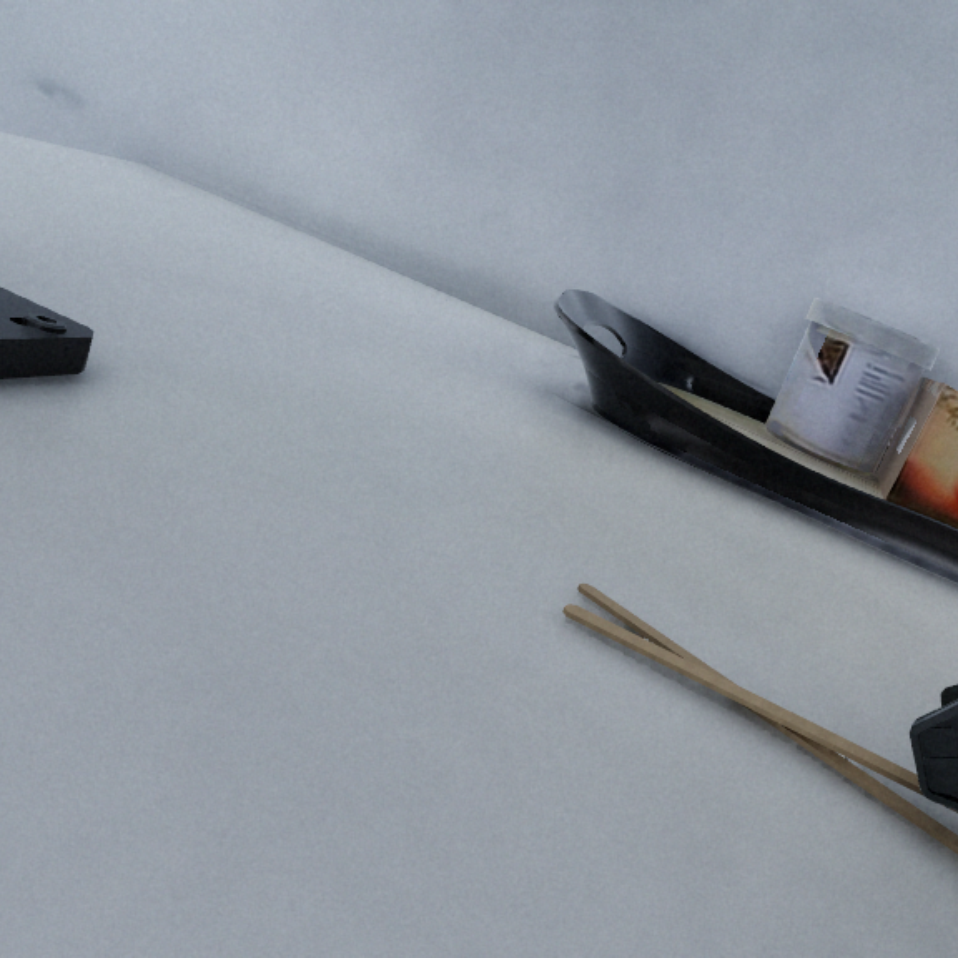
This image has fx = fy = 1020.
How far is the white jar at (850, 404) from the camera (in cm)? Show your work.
Real span ≈ 8.0 cm
Edge pixels: (786, 376), (897, 425)
Span in the image = sqrt((897 - 786)^2 + (425 - 376)^2) = 121 px
Depth = focal length * real span / span in the image = 1020 * 8.0 / 121 = 67.4 cm
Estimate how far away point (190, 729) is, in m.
0.141
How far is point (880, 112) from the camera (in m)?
0.706
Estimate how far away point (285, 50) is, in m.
0.757
